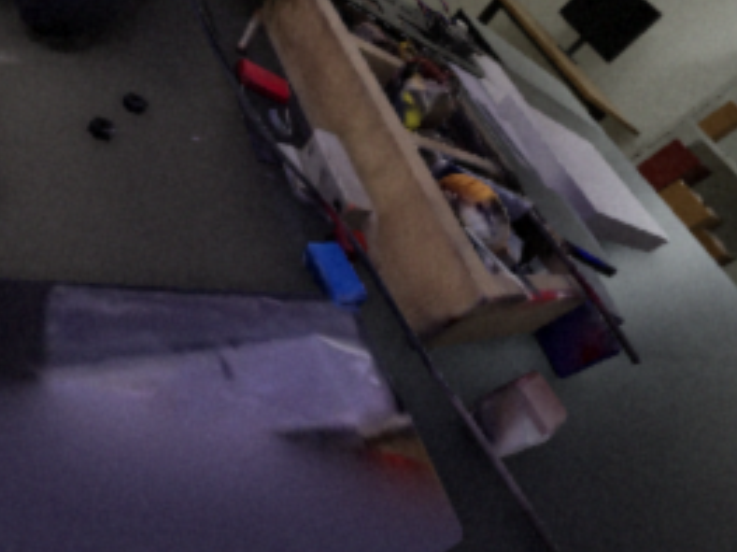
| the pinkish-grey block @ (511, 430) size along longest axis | 3.5 centimetres. |
